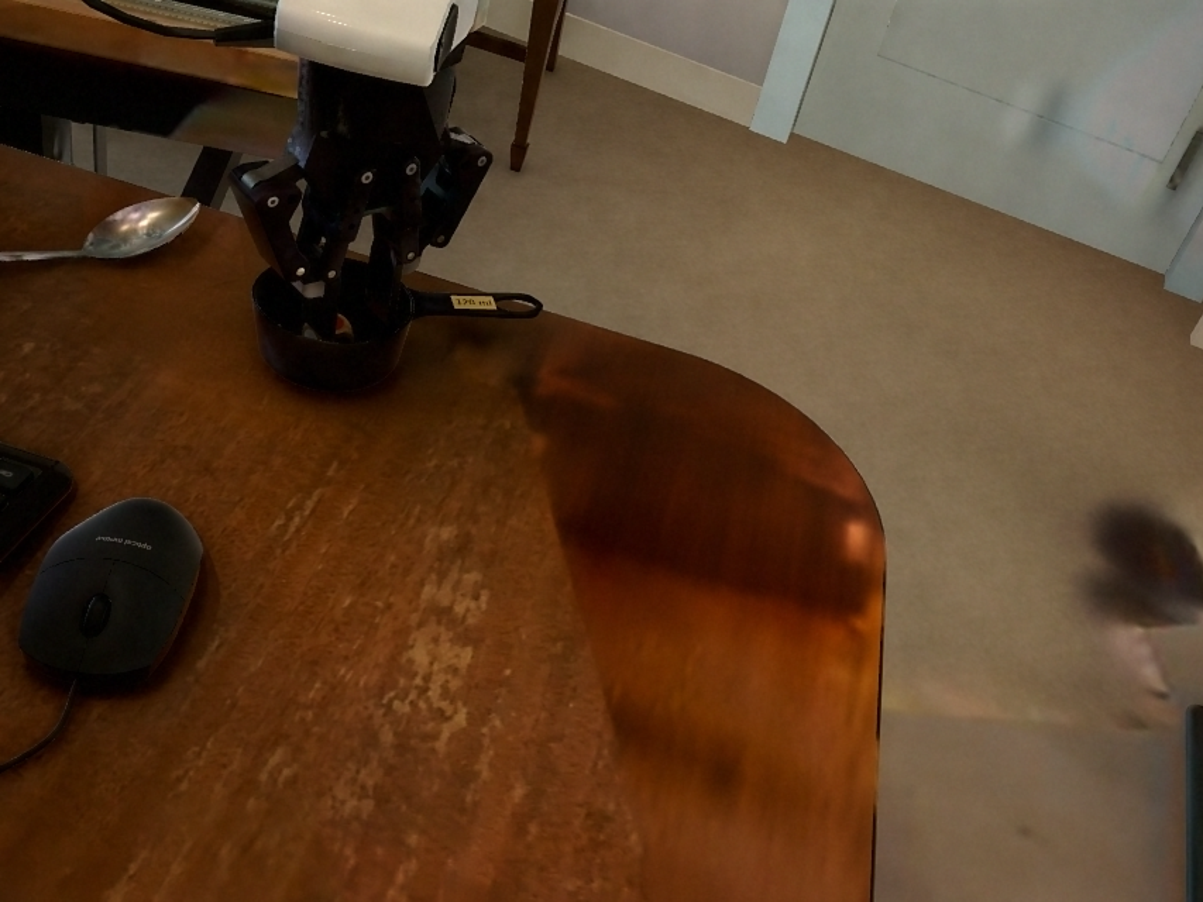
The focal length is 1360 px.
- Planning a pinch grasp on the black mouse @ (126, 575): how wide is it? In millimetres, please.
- Something like 64 millimetres.
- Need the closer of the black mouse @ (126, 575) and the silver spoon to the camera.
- The black mouse is the nearer one.
